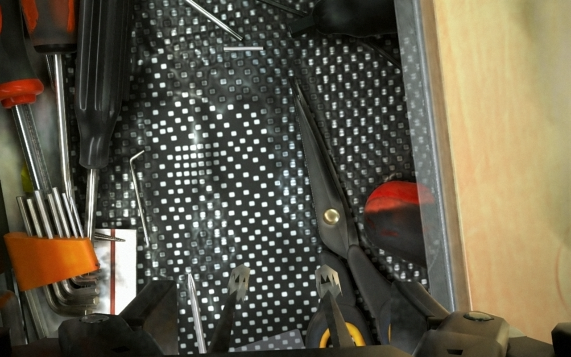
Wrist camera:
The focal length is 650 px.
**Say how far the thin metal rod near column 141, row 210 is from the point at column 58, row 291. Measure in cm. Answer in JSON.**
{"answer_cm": 5.9}

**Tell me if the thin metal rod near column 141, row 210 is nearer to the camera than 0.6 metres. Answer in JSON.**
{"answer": true}

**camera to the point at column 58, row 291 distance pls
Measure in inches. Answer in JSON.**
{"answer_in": 13.2}

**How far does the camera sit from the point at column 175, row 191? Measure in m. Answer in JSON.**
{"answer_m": 0.341}

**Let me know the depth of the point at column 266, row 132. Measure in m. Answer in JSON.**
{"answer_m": 0.337}

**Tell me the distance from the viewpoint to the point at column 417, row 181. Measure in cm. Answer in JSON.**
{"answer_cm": 27.0}

